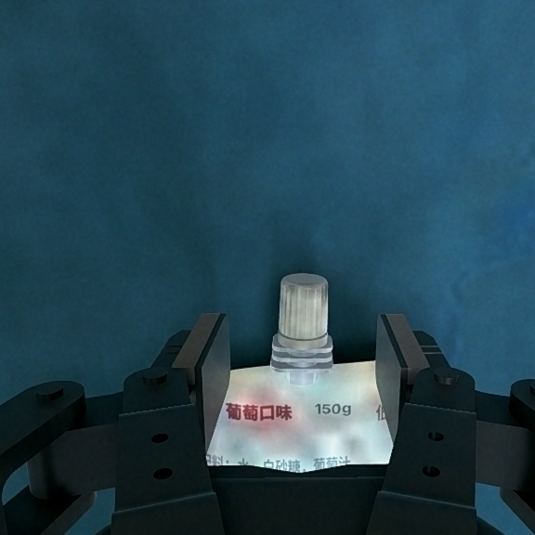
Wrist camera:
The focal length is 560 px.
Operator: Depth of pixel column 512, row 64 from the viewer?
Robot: 16.7 cm
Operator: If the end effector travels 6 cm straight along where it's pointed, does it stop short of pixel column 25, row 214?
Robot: no
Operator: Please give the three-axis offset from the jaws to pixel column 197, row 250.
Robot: 3.3 cm to the left, 2.2 cm up, 3.0 cm forward
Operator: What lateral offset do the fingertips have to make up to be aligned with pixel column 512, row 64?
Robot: 6.3 cm to the right
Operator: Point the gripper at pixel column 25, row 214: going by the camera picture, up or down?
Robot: up
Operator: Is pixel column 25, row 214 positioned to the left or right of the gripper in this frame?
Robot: left
